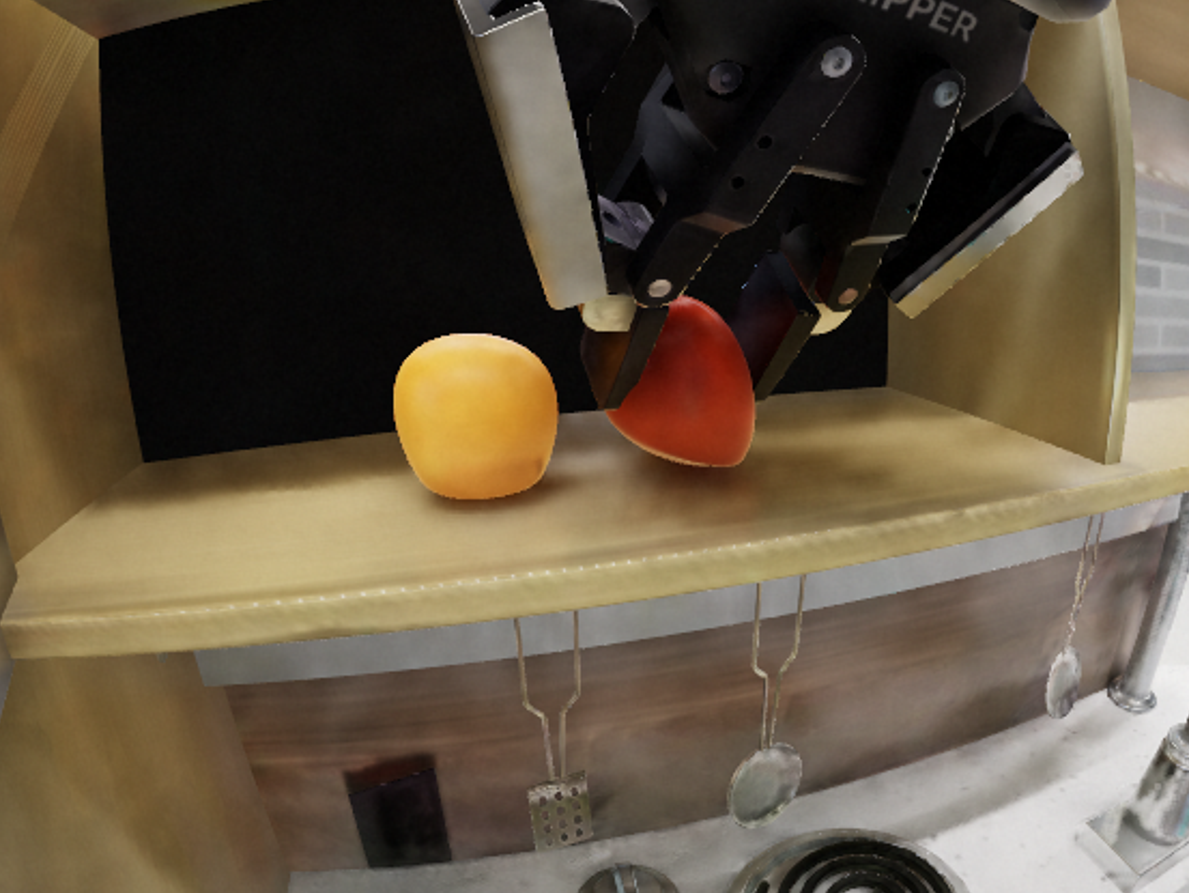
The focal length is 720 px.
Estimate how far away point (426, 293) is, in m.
0.247
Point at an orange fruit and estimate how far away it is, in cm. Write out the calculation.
Pixel: (463, 444)
Endpoints: (475, 334), (475, 498)
Apparent size = 498 − 334 = 164 px
Actual size ≈ 3.9 cm
Depth = focal length × actual size ÷ apparent size = 720 × 3.9 ÷ 164 = 17.1 cm
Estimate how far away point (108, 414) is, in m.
0.223
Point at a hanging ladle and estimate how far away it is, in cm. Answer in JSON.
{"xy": [1067, 661], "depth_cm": 31.6}
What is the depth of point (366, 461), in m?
0.223
